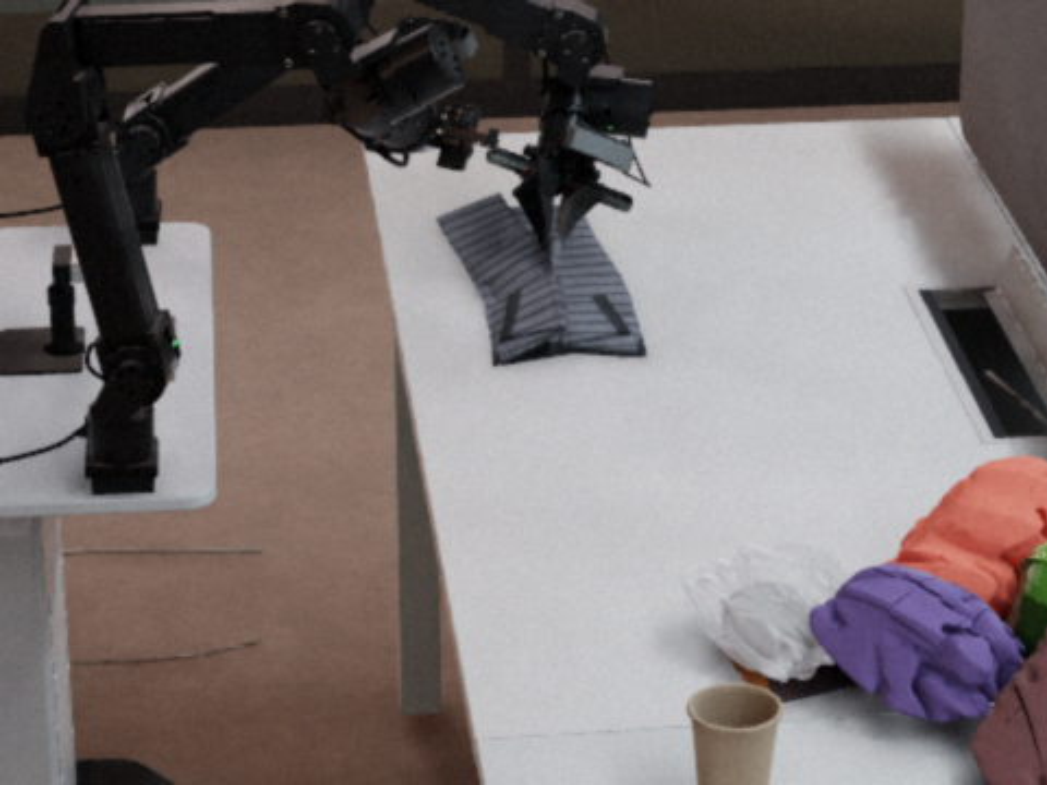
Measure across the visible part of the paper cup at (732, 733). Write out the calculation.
Physical span ≈ 6.5 cm
Edge pixels: (693, 733), (775, 733)
Span in pixels = 775 − 693 = 82 px
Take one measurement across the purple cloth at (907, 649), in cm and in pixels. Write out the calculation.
Physical span ≈ 11.6 cm
Edge pixels: (879, 693), (952, 583)
Span in pixels = √((952 − 879)² + (693 − 583)²) = 132 px
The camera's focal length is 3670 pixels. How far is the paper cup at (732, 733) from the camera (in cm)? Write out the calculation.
Distance from the camera = focal length × physical span / span in pixels = 3670 × 6.5 / 82 = 290.9 cm
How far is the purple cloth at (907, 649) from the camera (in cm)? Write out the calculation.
Distance from the camera = focal length × physical span / span in pixels = 3670 × 11.6 / 132 = 322.5 cm
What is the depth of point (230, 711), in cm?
457.8
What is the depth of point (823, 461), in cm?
354.2
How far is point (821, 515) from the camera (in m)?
3.436
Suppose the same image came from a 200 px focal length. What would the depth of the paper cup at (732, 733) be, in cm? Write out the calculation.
Distance from the camera = focal length × physical span / span in pixels = 200 × 6.5 / 82 = 15.9 cm
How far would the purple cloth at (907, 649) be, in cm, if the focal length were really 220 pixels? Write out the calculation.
Distance from the camera = focal length × physical span / span in pixels = 220 × 11.6 / 132 = 19.3 cm
